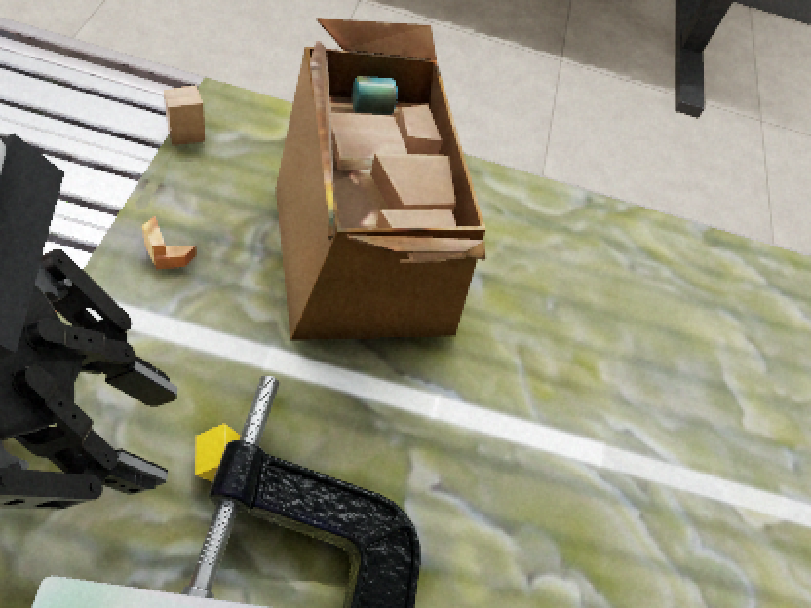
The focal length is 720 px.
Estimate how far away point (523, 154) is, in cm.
182.1
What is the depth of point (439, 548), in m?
0.460
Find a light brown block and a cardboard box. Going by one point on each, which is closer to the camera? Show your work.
Light brown block: at (192, 131), depth ≈ 60.2 cm
Cardboard box: at (357, 303), depth ≈ 48.7 cm
Depths: 48.7 < 60.2
Closer to the camera: cardboard box
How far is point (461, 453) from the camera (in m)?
0.499
